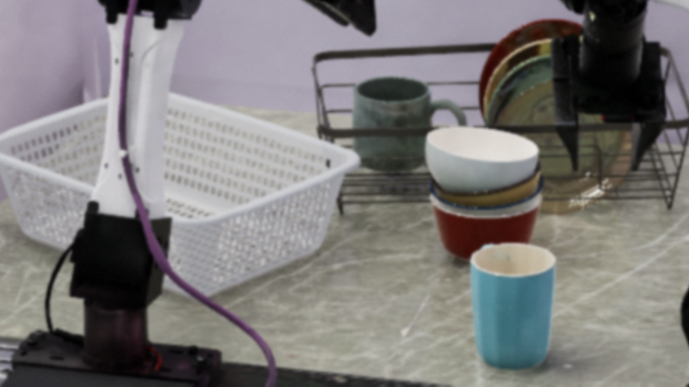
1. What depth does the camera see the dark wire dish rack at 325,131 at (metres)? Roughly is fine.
It's roughly 3.8 m from the lens.
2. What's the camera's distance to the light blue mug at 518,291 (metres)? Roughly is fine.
It's about 3.4 m away.
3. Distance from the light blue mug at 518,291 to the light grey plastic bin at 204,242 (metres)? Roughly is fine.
Roughly 0.4 m.
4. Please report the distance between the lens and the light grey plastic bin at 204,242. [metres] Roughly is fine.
That's 3.6 m.
